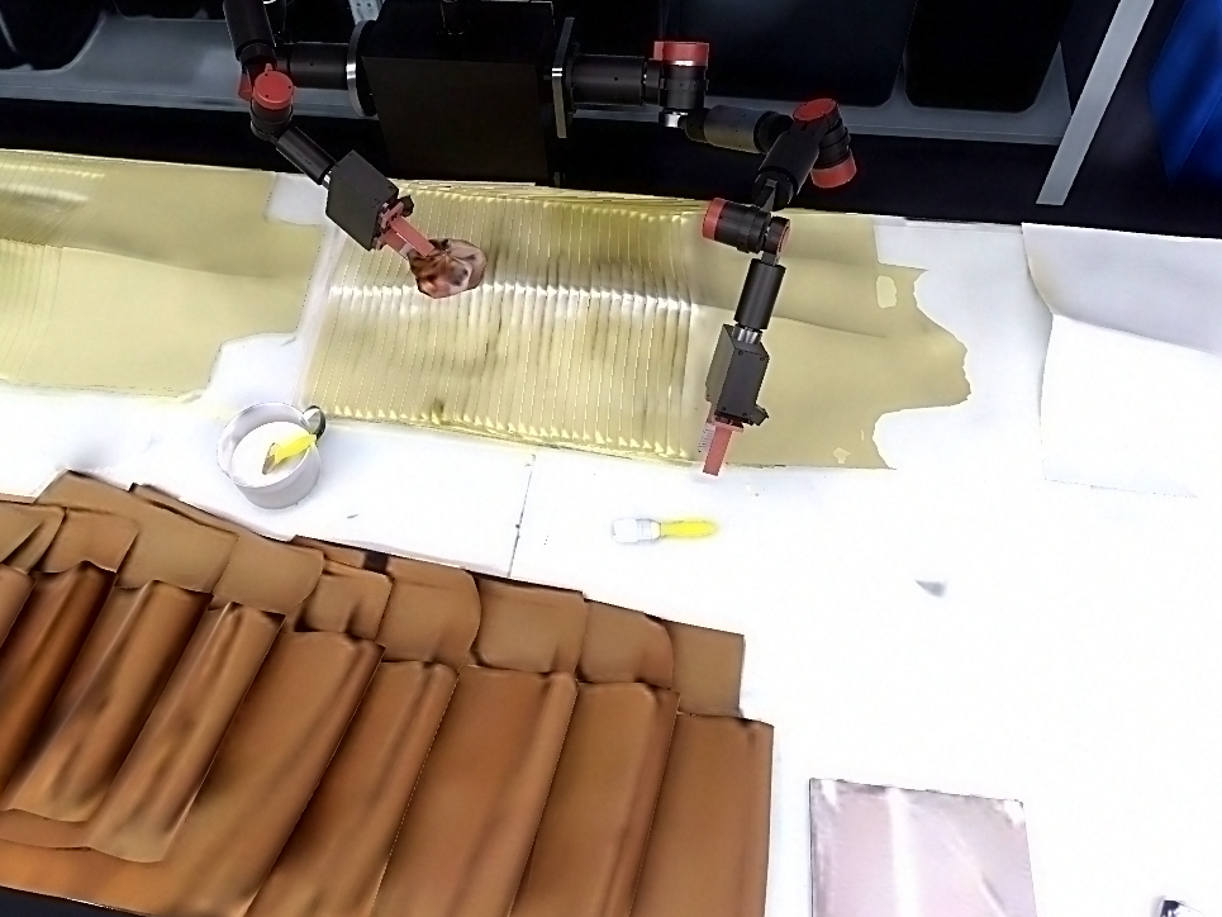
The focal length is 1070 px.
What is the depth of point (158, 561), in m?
1.529
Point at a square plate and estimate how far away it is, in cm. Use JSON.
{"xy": [963, 856], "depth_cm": 120.2}
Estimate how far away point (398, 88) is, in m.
1.794
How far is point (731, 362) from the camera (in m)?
1.285
